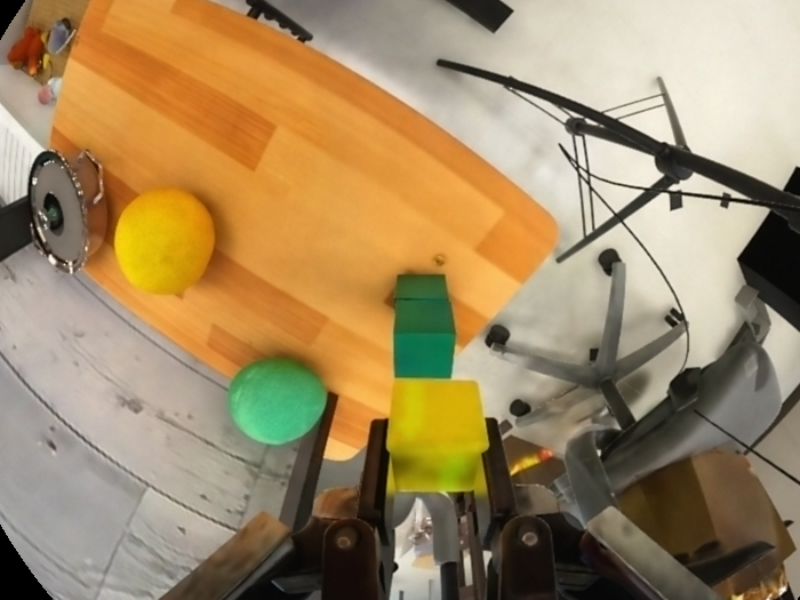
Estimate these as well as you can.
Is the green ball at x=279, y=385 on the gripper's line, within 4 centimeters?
no
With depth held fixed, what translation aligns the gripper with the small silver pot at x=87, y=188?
It needs 24.2 centimeters to the left and 9.3 centimeters up.
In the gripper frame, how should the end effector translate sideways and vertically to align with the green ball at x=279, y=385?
The sideways and vertical offset from the gripper's axis to the green ball at x=279, y=385 is 9.3 centimeters to the left and 4.4 centimeters down.
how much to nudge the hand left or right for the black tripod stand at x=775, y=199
31.6 centimeters to the right, approximately.
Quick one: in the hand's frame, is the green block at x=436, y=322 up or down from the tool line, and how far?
It's 0.8 centimeters up.
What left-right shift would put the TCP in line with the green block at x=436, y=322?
Looks like 0.2 centimeters to the right.
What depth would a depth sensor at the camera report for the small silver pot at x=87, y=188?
Close to 14.5 centimeters.
